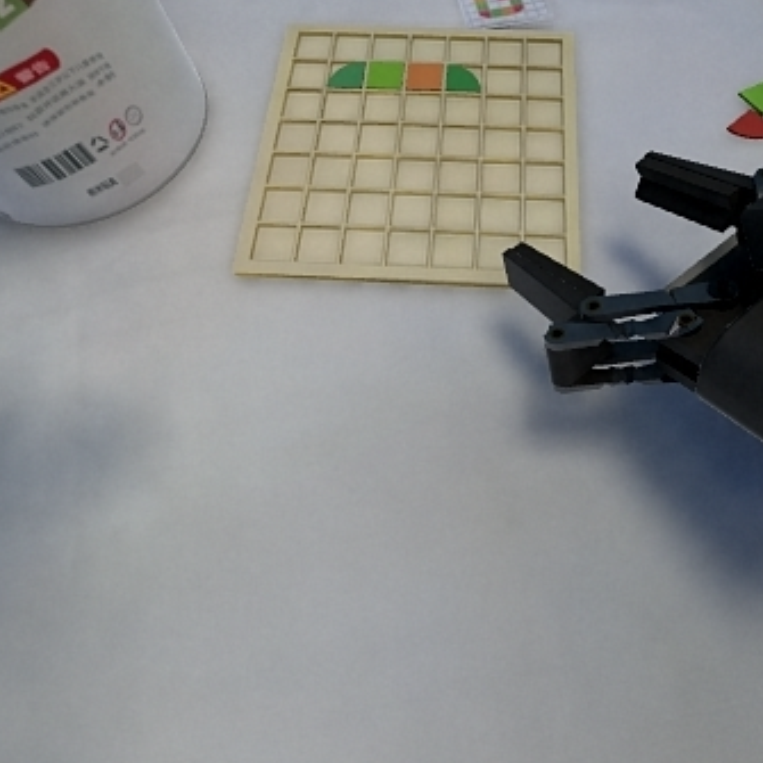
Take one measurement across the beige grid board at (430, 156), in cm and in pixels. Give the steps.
Physical span ≈ 22.1 cm
Edges: (260, 151), (578, 161)
Apparent span = √((578 − 260)² + (161 − 151)²) = 318 px
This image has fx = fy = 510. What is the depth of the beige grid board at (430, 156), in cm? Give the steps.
Distance = focal length × physical span / apparent span = 510 × 22.1 / 318 = 35.4 cm
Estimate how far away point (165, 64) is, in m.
0.322
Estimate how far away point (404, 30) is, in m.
0.400
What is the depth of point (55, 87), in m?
0.269
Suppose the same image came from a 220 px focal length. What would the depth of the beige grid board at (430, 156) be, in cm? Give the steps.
Distance = focal length × physical span / apparent span = 220 × 22.1 / 318 = 15.3 cm
